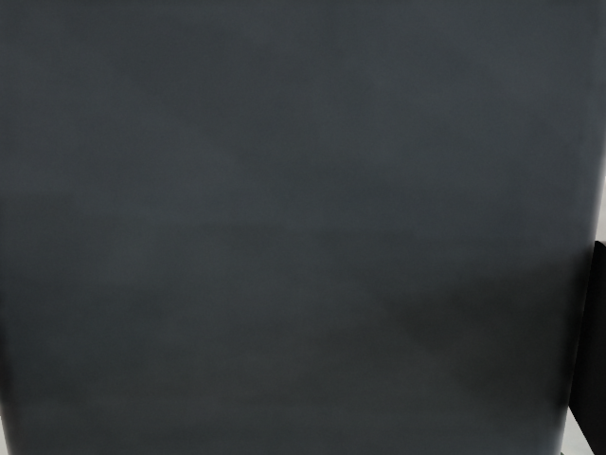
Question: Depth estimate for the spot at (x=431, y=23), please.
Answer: Estimated at 0.060 m.

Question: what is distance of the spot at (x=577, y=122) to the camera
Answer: It's about 0.063 m away.

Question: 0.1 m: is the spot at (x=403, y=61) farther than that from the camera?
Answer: No

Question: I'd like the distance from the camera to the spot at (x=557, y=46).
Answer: The camera is 0.061 m from the spot at (x=557, y=46).

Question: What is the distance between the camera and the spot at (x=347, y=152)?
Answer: It's 0.064 m away.

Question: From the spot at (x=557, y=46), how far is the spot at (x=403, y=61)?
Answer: Approximately 0.015 m.

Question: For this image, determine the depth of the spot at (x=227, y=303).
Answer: It's roughly 0.071 m from the lens.

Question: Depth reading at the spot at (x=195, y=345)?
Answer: Around 0.072 m.

